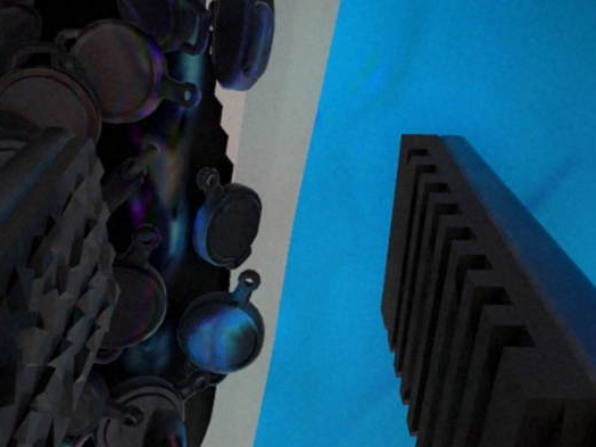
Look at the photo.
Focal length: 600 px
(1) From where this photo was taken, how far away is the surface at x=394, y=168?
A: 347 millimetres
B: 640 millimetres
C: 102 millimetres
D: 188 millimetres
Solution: C
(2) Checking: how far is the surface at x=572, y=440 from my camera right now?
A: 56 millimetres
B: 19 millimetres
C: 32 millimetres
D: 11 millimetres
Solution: C
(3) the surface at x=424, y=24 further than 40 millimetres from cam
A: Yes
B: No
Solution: A
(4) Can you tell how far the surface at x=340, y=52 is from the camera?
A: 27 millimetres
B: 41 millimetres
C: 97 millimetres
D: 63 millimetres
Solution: C
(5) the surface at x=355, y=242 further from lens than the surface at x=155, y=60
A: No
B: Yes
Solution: A
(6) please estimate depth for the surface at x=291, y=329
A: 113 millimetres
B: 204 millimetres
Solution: A
